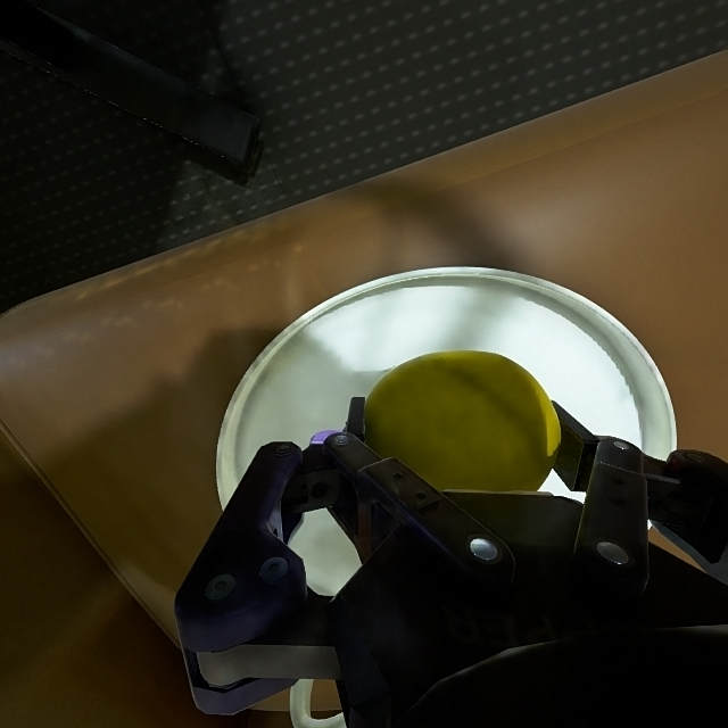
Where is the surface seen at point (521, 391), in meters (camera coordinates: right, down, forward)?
(0.055, 0.010, 0.121)

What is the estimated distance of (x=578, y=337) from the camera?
18.6 cm

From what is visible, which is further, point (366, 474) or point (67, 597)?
point (67, 597)

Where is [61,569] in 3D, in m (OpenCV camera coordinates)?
(-0.241, 0.164, 0.279)

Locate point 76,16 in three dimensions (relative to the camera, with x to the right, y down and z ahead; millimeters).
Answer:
(-444, -537, 539)

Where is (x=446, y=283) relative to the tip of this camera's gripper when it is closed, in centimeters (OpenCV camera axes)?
(0.2, -6.2, 0.7)

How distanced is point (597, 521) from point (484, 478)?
0.140 feet

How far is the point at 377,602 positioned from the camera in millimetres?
65

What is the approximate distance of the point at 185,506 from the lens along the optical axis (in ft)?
0.806

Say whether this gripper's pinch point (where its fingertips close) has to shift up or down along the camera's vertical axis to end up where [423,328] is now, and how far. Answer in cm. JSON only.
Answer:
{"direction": "up", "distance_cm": 4.0}

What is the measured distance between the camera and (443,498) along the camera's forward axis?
0.082 meters

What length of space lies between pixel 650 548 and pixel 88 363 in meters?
0.281

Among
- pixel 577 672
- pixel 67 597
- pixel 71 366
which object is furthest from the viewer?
pixel 67 597

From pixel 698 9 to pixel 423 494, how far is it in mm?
841

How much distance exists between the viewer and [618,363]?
19.1cm

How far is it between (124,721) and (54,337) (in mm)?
326

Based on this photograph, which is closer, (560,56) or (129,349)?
(129,349)

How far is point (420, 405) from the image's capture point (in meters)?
0.122

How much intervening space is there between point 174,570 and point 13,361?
193 millimetres

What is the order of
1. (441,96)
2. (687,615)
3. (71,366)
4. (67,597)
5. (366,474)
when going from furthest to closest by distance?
(441,96), (67,597), (71,366), (366,474), (687,615)

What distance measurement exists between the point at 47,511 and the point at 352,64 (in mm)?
685

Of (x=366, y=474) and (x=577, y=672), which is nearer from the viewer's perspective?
(x=577, y=672)

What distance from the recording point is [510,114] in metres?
0.558

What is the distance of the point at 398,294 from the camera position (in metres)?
0.178

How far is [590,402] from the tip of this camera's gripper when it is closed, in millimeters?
95

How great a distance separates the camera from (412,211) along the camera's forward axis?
193 millimetres

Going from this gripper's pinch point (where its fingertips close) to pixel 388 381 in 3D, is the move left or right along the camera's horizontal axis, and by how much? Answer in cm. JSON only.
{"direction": "left", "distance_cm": 3.0}
